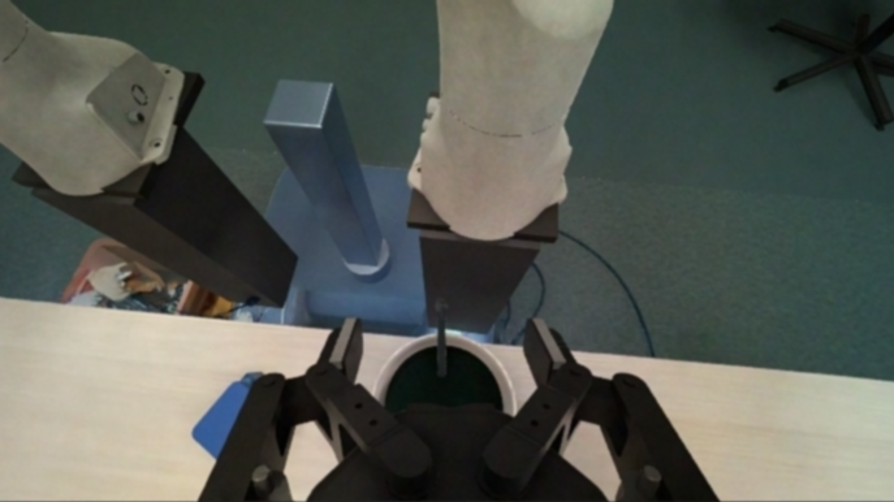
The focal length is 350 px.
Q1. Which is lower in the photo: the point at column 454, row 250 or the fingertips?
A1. The fingertips

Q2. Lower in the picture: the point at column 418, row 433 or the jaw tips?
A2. The point at column 418, row 433

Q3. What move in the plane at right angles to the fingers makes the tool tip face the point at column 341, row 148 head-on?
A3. Left by 13.7 centimetres and up by 5.7 centimetres

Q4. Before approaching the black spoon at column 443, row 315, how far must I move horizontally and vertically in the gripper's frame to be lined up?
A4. Right by 0.5 centimetres and down by 4.9 centimetres

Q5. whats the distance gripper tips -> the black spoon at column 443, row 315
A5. 10.4 centimetres

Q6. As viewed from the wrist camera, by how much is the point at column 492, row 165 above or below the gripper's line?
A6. Up by 6.3 centimetres

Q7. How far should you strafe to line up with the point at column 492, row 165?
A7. Right by 4.8 centimetres

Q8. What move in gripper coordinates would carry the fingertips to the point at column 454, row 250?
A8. Right by 2.5 centimetres, down by 4.8 centimetres and forward by 24.4 centimetres

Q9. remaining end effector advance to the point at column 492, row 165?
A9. 15.5 centimetres

